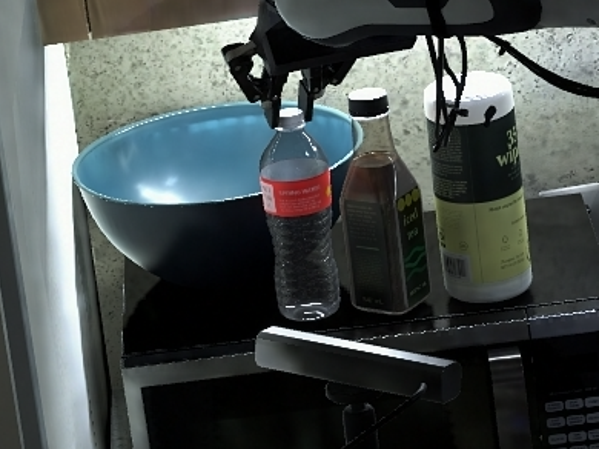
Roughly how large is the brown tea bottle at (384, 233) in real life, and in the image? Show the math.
Real span ≈ 19.4 cm
Edge pixels: (371, 116), (393, 314)
Apparent span = sqrt((393 - 371)^2 + (314 - 116)^2) = 199 px
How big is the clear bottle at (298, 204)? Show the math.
Real span ≈ 18.6 cm
Edge pixels: (287, 127), (315, 319)
Apparent span = sqrt((315 - 287)^2 + (319 - 127)^2) = 194 px
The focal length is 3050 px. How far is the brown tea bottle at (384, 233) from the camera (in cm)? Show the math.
Distance = focal length * real span / apparent span = 3050 * 19.4 / 199 = 297.3 cm
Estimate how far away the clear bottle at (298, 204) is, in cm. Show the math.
Distance = focal length * real span / apparent span = 3050 * 18.6 / 194 = 292.4 cm
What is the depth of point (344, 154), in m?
3.106
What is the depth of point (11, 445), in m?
2.201
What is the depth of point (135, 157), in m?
3.177
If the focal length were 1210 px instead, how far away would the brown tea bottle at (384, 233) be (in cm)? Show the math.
Distance = focal length * real span / apparent span = 1210 * 19.4 / 199 = 118.0 cm
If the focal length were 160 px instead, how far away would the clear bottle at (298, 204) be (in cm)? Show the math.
Distance = focal length * real span / apparent span = 160 * 18.6 / 194 = 15.3 cm
